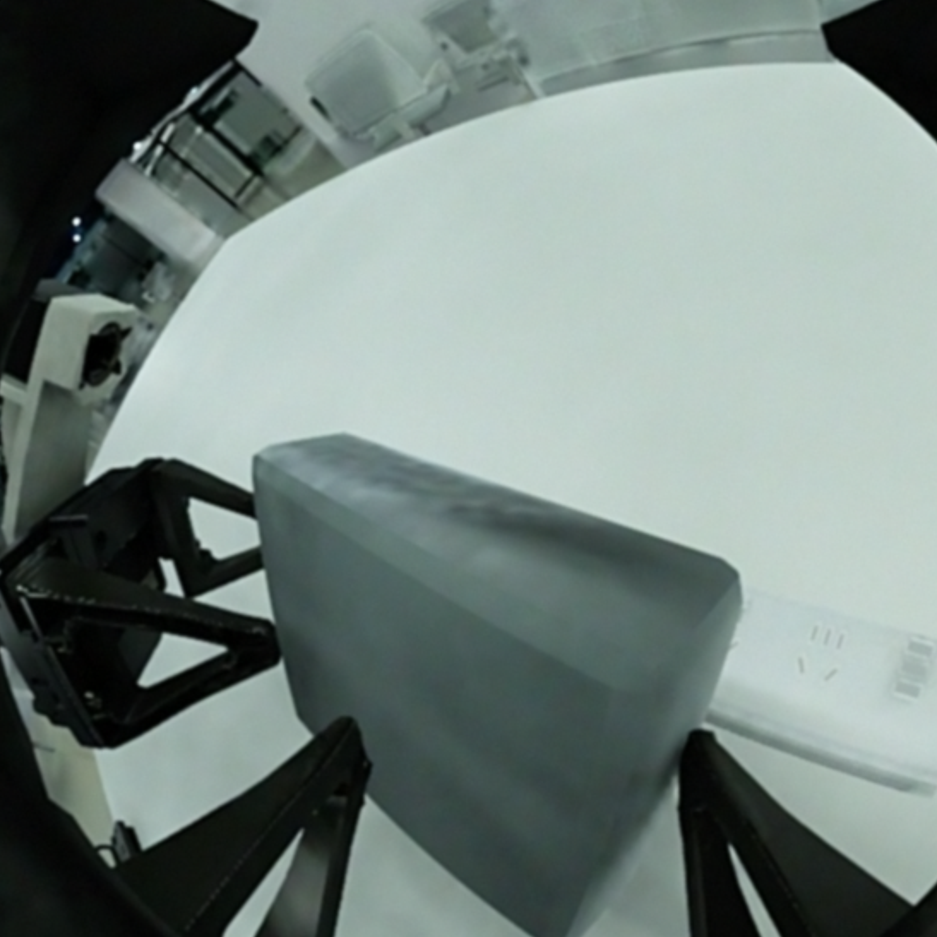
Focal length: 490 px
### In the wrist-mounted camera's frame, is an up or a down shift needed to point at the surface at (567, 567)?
up

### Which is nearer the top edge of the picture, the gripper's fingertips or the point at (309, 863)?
the gripper's fingertips

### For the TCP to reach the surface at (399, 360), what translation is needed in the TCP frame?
left by 12.2 cm, up by 2.9 cm, forward by 35.4 cm

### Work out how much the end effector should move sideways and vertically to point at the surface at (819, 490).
right by 13.6 cm, up by 0.7 cm

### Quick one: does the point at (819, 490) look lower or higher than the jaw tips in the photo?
higher

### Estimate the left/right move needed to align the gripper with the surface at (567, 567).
right by 0.7 cm

